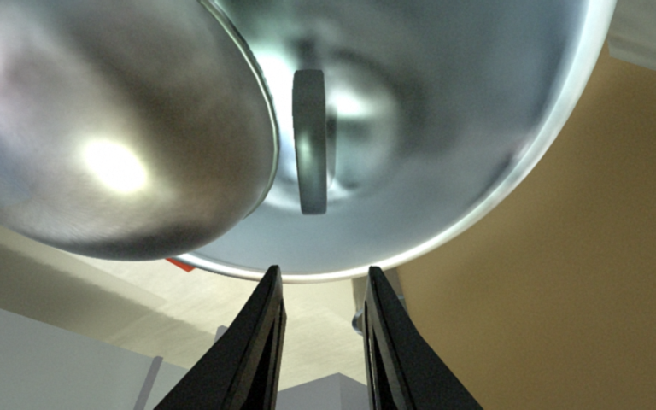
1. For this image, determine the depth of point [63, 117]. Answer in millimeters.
114
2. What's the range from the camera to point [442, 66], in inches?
6.7
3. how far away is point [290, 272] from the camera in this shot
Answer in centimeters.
31.8
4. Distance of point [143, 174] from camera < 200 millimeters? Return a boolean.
true
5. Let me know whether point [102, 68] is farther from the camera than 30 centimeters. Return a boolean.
false
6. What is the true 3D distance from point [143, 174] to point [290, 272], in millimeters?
211
